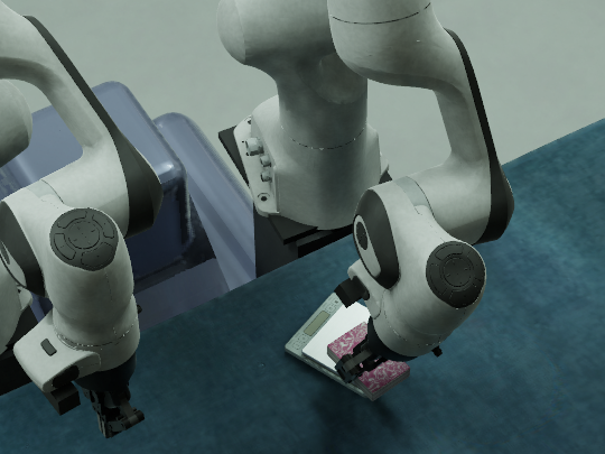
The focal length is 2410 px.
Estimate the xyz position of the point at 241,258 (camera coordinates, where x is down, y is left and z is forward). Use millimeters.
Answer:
(46, 89, 3507)

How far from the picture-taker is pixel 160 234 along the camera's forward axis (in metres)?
3.185

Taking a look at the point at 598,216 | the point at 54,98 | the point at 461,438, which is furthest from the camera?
the point at 598,216

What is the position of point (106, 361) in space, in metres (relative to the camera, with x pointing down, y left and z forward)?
(0.140, 0.204, 2.515)

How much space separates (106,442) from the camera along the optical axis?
2.894 metres

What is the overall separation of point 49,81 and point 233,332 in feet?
1.957

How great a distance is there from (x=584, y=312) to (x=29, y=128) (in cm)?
74.4

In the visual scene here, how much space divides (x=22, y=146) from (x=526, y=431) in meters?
0.692

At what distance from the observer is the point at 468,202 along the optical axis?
2.646m

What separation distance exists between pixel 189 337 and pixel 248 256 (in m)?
0.526

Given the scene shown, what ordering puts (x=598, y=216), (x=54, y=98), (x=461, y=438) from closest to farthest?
1. (x=54, y=98)
2. (x=461, y=438)
3. (x=598, y=216)

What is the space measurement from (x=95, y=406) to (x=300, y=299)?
18.36 inches

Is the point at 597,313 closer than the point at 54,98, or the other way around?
the point at 54,98

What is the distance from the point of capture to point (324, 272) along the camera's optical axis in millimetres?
3051

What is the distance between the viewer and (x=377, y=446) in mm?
2886

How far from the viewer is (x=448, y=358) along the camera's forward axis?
2.966 metres

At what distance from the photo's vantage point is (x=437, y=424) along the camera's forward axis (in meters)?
2.905

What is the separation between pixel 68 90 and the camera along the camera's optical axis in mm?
2502

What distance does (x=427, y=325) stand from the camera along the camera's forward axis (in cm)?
262.2

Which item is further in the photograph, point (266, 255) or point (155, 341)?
point (266, 255)

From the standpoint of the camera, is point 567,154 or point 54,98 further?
point 567,154

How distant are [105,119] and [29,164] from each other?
63.1 centimetres

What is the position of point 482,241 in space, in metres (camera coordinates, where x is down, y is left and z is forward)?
(0.016, -0.200, 2.685)
